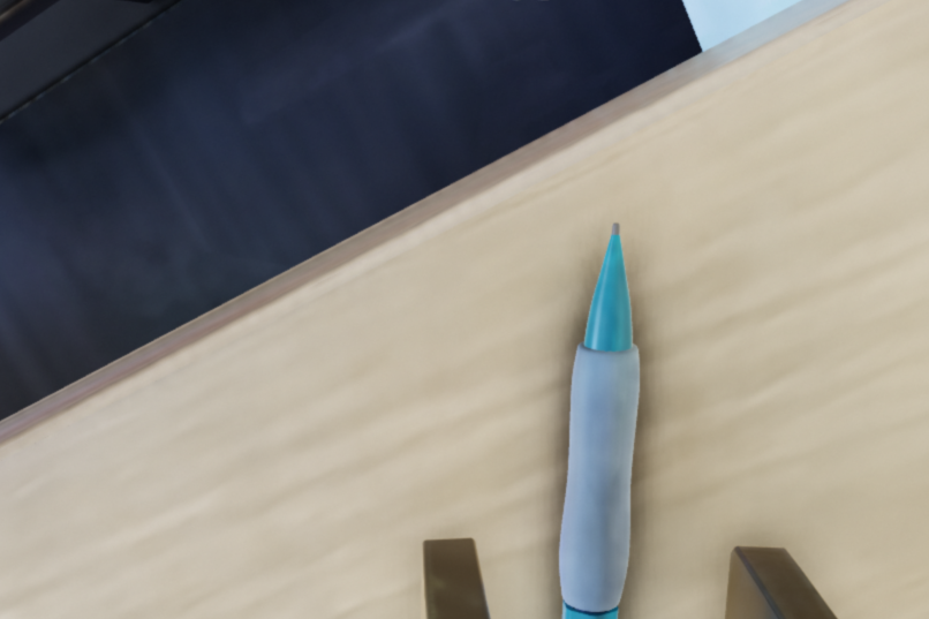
Give the along-axis distance from the fingertip plane to the teal pen at 601,534. (Unit: cm) No need to be exact. Digits only.
1
is point 212,419 more right than the gripper fingers
no
Tell me how far into the scene point 212,419 sits, measured from the camera. (Unit: cm) No need to be exact. Digits only.
18
vertical offset, wrist-cam image, gripper line to point 212,419
(Unit: cm) No need to be exact.
2 up
